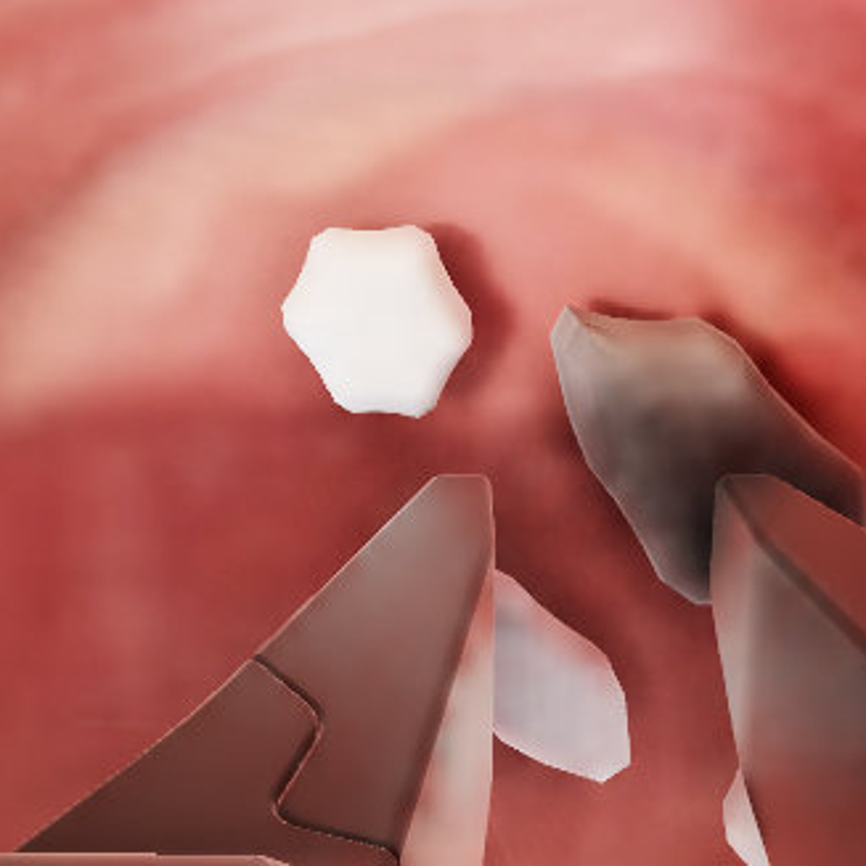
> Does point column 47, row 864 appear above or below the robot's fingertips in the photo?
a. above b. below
b
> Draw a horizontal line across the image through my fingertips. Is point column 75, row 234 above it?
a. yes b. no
a
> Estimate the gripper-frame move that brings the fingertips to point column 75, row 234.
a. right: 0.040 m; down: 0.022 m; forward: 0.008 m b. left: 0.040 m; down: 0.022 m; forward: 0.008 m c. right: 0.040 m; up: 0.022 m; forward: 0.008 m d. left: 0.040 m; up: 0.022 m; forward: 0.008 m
d
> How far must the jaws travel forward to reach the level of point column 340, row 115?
0.011 m
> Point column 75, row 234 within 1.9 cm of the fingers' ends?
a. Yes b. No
b
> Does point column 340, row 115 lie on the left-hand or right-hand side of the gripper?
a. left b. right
a
